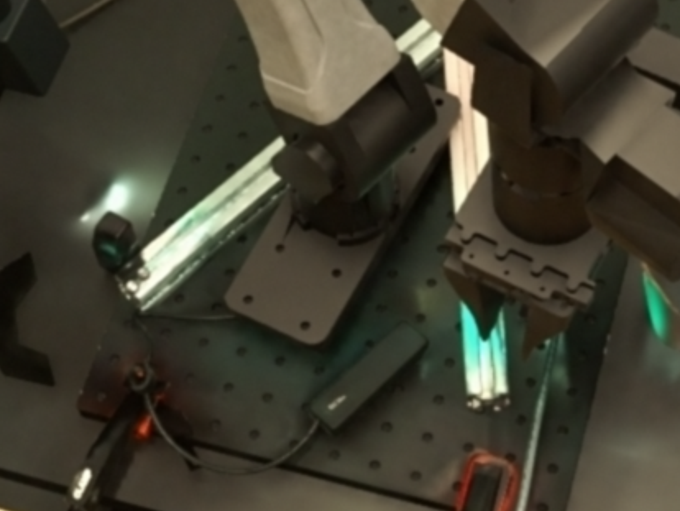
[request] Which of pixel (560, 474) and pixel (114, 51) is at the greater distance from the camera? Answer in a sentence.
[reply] That's pixel (114, 51).
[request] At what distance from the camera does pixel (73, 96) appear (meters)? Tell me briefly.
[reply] About 1.236 meters.
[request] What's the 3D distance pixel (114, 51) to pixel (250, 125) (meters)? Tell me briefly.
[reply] 0.127 meters
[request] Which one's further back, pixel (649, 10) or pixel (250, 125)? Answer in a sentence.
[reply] It's pixel (250, 125).
